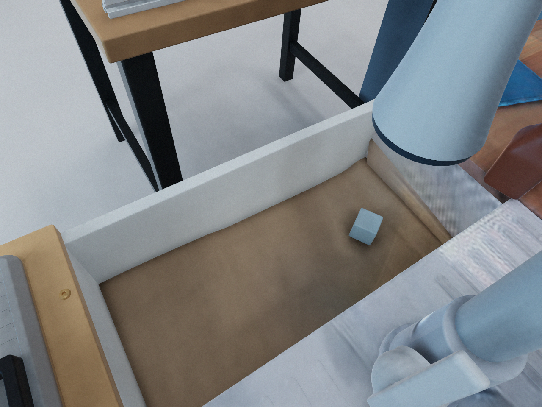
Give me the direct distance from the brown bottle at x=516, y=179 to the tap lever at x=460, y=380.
About 9.0 inches, straight-line.
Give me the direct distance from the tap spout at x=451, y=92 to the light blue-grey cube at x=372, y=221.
About 9.9 inches, straight-line.
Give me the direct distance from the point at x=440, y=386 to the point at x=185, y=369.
About 8.9 inches, straight-line.
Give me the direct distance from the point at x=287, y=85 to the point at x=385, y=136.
About 43.5 inches, straight-line.
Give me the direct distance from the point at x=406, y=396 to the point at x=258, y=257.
About 9.3 inches, straight-line.
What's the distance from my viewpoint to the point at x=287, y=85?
That's 47.0 inches.
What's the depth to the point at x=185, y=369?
Somewhere near 11.5 inches.
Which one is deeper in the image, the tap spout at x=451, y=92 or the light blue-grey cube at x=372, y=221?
The light blue-grey cube sits farther back.
